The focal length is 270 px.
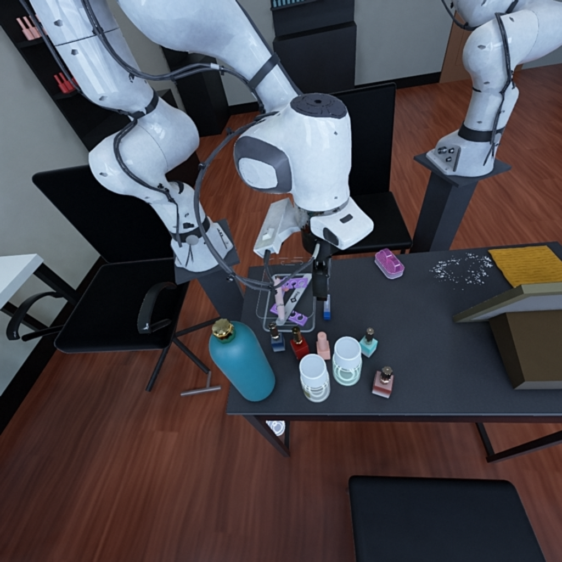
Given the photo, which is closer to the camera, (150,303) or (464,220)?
(150,303)

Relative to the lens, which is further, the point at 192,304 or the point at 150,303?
the point at 192,304

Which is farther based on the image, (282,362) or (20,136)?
(20,136)

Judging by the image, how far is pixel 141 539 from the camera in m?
1.014

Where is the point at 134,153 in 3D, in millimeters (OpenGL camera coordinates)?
(-294, 254, -540)

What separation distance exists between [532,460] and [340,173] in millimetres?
1304

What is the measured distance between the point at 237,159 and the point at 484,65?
2.387 feet

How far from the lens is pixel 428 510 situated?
61.4cm

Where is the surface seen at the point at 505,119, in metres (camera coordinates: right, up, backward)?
(0.651, 0.467, -0.781)

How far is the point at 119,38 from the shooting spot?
0.460m

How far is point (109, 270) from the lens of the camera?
126.4cm

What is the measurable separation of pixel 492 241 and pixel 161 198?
1876 millimetres

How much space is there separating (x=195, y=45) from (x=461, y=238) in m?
1.839

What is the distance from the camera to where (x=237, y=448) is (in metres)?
1.157

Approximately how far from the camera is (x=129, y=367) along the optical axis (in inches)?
58.98

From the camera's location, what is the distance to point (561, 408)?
0.457 metres

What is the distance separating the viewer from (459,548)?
568 millimetres
